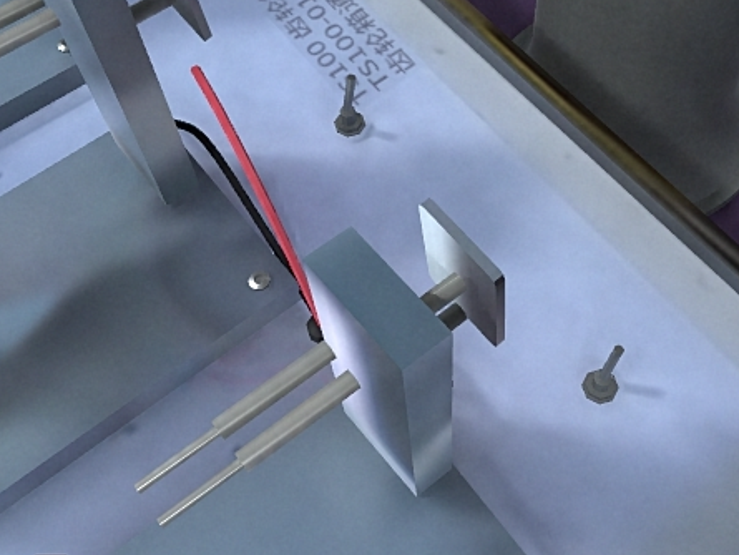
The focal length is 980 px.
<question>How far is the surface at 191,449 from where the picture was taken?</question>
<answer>15.2 cm</answer>
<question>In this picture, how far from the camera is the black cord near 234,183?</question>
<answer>24.8 cm</answer>
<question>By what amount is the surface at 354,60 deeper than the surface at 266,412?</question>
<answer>4.7 cm</answer>
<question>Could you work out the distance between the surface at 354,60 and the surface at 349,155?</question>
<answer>3.3 cm</answer>
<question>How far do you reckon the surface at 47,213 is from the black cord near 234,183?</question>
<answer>4.8 cm</answer>
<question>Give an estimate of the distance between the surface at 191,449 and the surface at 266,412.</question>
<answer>8.2 cm</answer>
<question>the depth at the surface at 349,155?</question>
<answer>26.5 cm</answer>
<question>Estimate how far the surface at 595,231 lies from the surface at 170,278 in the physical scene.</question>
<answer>10.7 cm</answer>
